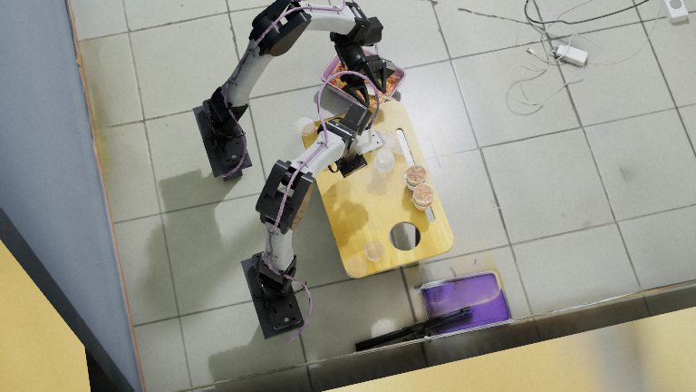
please estimate depth for the spot at pixel (415, 124)
Answer:
That's 3.02 metres.
Quick one: depth of the spot at pixel (394, 185)?
Answer:
It's about 2.69 metres away.
In terms of distance to the camera, which is greater: the clear plastic cup at (372, 251) or the white charger plug at (580, 54)?
Answer:
The white charger plug is more distant.
